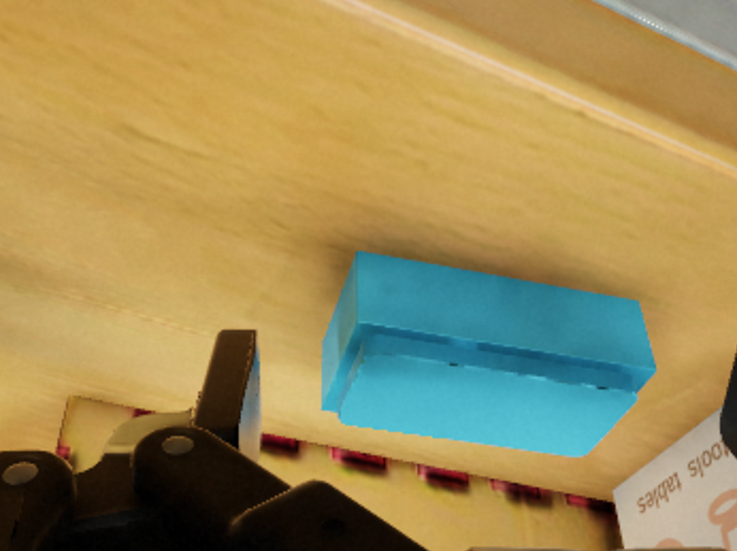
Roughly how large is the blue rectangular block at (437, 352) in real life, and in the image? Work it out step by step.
Physical span ≈ 6.6 cm
Opposite edges: (326, 332), (640, 389)
Span in the image = √((640 - 326)² + (389 - 332)²) = 319 px
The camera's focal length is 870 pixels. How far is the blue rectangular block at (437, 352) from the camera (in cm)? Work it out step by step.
Depth = focal length · physical span / span in the image = 870 · 6.6 / 319 = 18.0 cm
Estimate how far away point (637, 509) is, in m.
0.244
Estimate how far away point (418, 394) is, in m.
0.179
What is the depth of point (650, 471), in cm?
24.3
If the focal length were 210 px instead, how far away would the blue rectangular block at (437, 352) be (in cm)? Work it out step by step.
Depth = focal length · physical span / span in the image = 210 · 6.6 / 319 = 4.3 cm
